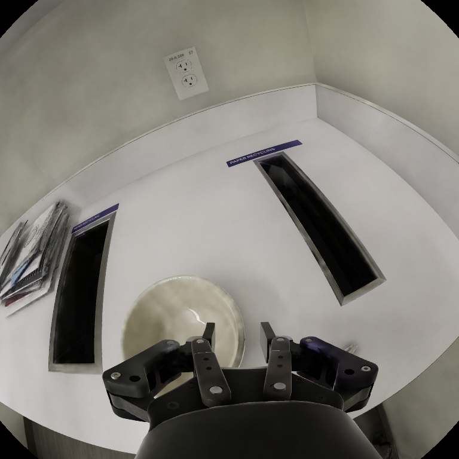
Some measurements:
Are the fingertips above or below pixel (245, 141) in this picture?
below
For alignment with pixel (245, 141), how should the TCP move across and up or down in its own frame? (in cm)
3.3 centimetres right, 33.2 centimetres up
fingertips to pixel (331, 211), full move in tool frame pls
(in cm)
14.7 centimetres right, 12.6 centimetres up, 10.8 centimetres forward
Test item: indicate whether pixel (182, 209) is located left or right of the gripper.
left
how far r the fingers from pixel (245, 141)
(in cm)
43.7 centimetres
